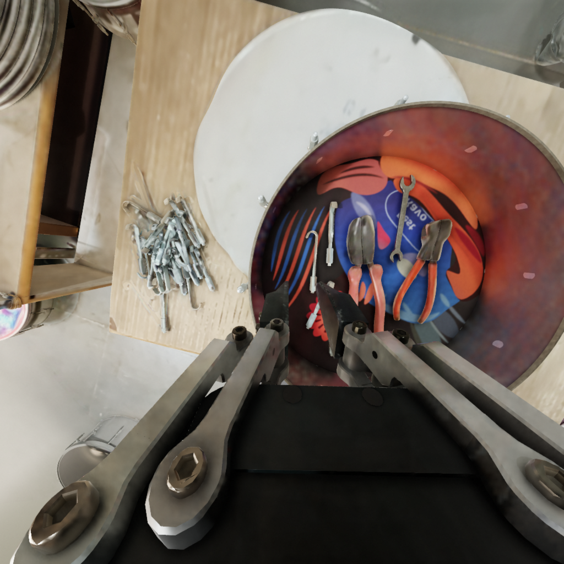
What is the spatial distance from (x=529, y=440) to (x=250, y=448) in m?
0.05

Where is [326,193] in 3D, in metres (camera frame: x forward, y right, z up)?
(0.241, 0.059, 0.117)

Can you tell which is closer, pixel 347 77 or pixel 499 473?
pixel 499 473

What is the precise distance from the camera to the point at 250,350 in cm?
5.0

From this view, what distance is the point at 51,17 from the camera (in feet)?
0.87

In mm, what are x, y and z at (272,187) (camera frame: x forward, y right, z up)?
(247, -12, 127)

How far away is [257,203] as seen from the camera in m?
0.25

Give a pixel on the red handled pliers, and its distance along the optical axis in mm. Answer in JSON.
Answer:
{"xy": [357, 255], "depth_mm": 237}

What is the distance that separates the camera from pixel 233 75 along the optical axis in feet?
0.73

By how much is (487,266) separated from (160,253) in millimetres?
440

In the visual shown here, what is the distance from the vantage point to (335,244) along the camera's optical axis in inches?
9.88

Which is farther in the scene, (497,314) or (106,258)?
(106,258)

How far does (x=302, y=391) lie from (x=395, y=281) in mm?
264

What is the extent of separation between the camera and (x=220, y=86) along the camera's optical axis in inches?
8.86

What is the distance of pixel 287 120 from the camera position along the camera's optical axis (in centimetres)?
23.5

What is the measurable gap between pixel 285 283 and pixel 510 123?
22.9 centimetres

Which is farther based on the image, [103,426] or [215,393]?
[103,426]

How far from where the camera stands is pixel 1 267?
35.4 centimetres
